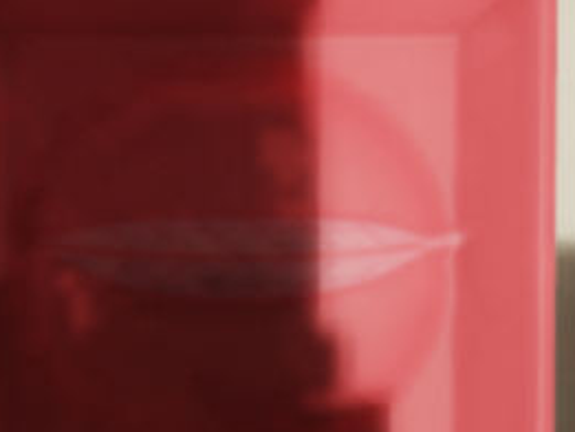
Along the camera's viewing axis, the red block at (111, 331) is 0.100 m out.
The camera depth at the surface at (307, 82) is 0.103 m.
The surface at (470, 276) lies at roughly 0.104 m from the camera.
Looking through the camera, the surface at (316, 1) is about 0.102 m away.
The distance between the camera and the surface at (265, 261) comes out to 0.101 m.
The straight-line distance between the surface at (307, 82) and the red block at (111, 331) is 0.026 m.
